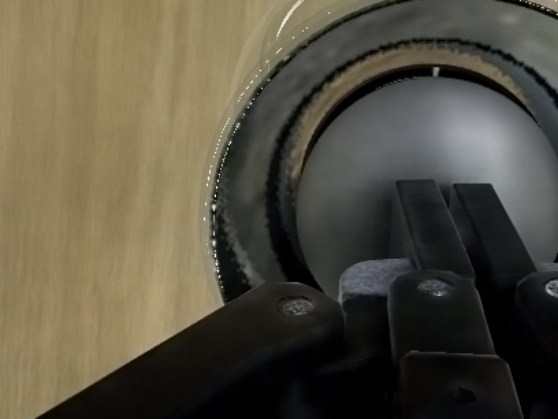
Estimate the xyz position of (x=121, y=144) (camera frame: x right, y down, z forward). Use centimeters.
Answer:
(-6.9, -2.9, 41.8)

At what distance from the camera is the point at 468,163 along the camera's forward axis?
0.174 metres

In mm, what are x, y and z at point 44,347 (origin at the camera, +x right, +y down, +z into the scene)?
(-108, 63, 442)

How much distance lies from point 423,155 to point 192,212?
0.261 metres

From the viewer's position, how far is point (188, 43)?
1.333 ft

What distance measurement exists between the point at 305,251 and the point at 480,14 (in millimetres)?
55

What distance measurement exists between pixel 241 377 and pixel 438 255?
44 mm

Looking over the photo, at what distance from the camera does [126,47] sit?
407 mm

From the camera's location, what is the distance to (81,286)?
17.12 inches

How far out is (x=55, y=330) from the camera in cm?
44.0

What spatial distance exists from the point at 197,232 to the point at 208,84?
0.219 feet

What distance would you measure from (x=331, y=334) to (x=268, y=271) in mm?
61

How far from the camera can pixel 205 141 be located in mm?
418

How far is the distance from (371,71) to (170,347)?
0.085 m

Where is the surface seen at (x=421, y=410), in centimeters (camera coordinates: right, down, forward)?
(1.4, 2.0, 9.6)

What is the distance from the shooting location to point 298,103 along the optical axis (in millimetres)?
171

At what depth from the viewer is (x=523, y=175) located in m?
0.176

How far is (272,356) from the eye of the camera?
113 mm
